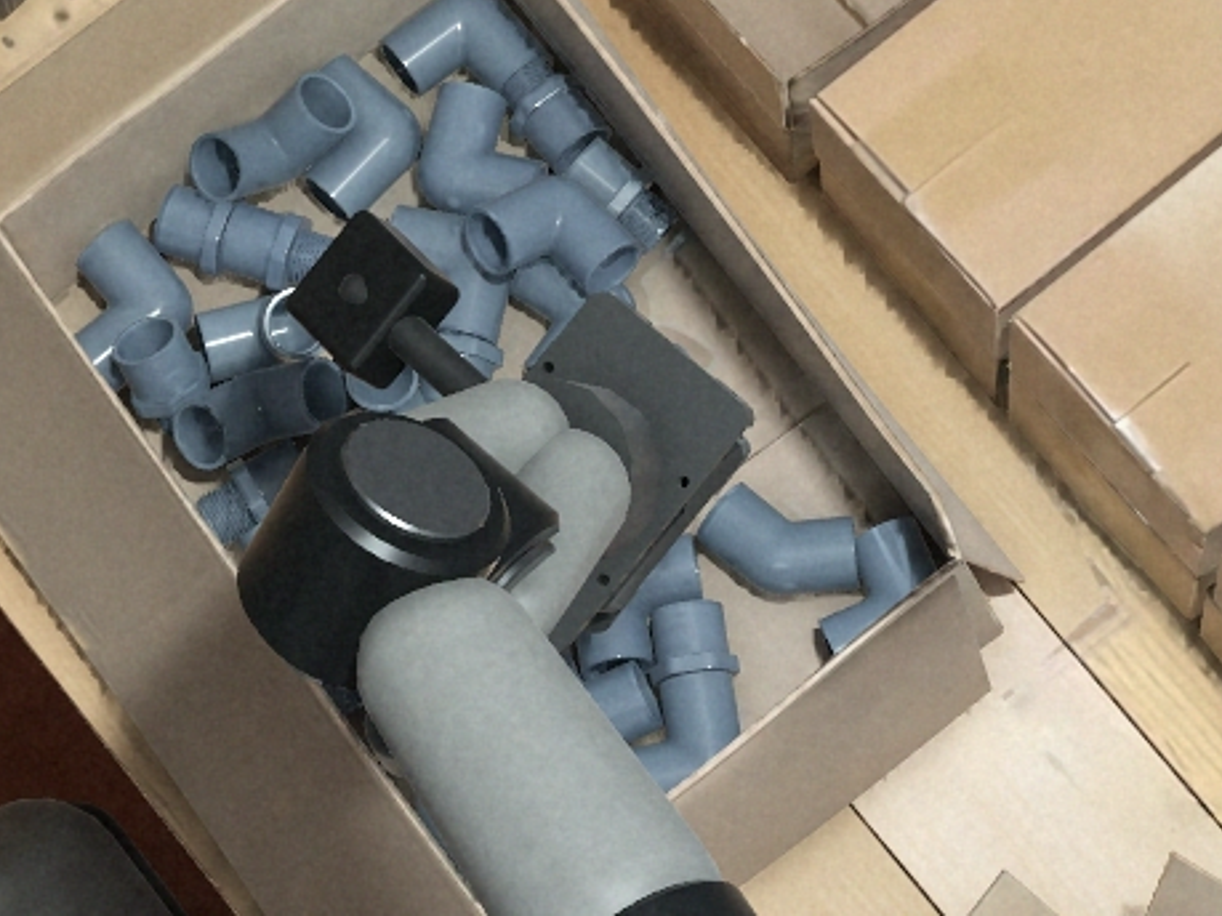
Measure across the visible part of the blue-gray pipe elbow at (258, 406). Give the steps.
Real span ≈ 2.6 cm
Opposite edges: (246, 372), (271, 439)
Span in the image = √((271 - 246)² + (439 - 372)²) = 72 px
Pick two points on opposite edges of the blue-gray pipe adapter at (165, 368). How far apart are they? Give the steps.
Real span ≈ 2.8 cm
Opposite edges: (130, 395), (191, 349)
Span in the image = √((191 - 130)² + (395 - 349)²) = 76 px
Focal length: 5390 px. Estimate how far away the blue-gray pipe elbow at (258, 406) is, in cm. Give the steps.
Depth = focal length · real span / span in the image = 5390 · 2.6 / 72 = 194.6 cm
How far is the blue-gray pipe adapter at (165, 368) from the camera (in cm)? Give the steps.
Depth = focal length · real span / span in the image = 5390 · 2.8 / 76 = 198.6 cm
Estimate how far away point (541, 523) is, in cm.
159.3
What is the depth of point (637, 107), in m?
1.89
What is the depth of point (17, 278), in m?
1.88
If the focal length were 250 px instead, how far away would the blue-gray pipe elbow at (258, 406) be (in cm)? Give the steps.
Depth = focal length · real span / span in the image = 250 · 2.6 / 72 = 9.0 cm
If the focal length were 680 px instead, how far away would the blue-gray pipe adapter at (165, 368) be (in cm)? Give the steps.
Depth = focal length · real span / span in the image = 680 · 2.8 / 76 = 25.1 cm
